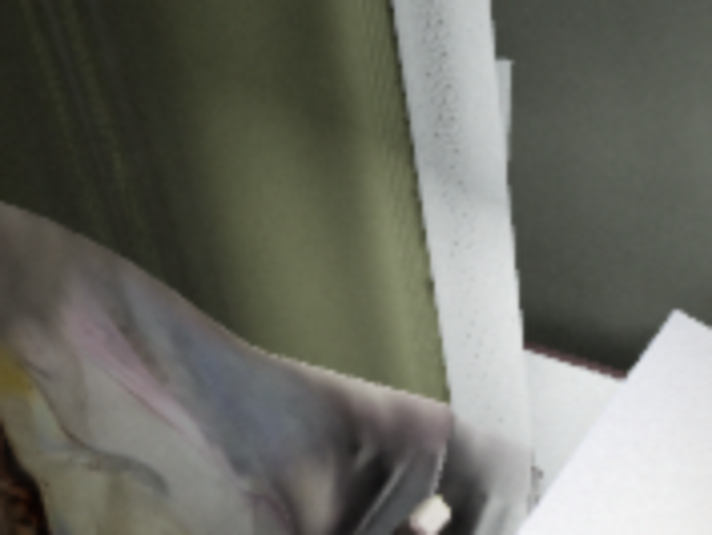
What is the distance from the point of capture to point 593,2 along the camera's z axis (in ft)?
4.480

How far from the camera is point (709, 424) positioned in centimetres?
74.9

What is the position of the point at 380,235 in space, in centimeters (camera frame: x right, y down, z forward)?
(1.5, -1.9, 81.5)

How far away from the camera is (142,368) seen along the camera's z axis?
125.9cm

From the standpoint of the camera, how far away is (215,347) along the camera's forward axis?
1068mm

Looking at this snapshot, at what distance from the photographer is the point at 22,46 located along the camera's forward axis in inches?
42.33

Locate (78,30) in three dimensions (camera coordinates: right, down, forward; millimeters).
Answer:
(-192, -165, 968)

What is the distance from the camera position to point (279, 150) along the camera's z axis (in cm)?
82.8

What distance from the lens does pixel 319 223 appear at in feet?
2.775

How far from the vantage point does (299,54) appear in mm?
769

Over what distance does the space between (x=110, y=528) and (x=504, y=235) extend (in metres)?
0.876

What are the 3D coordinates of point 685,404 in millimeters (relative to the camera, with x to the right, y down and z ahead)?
(188, 78, 756)

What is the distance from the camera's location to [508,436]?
2.715ft
